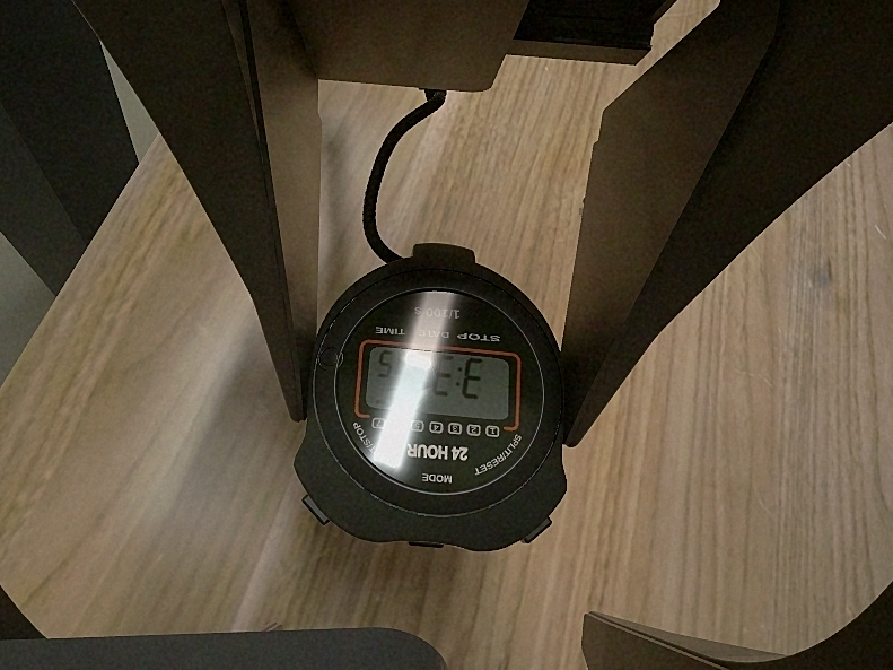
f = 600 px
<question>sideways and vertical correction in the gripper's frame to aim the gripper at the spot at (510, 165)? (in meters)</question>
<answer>right by 0.048 meters and up by 0.085 meters</answer>
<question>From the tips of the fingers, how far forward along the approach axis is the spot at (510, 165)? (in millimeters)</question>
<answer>approximately 193 millimeters</answer>
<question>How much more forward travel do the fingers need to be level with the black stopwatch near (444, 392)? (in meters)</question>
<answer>approximately 0.008 meters</answer>
